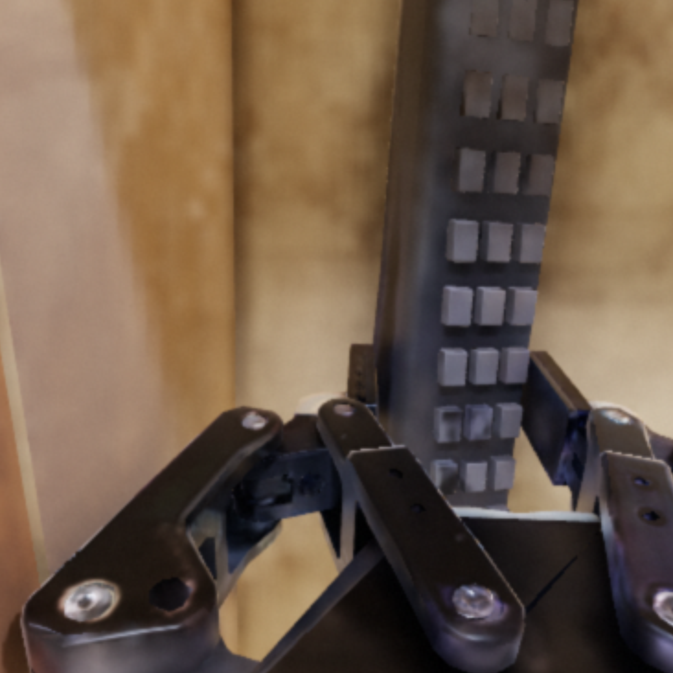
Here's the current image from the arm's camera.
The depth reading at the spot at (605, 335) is 18.4 cm.
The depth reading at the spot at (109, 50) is 8.8 cm.
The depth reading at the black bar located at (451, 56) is 12.3 cm.
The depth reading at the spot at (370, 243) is 17.7 cm.
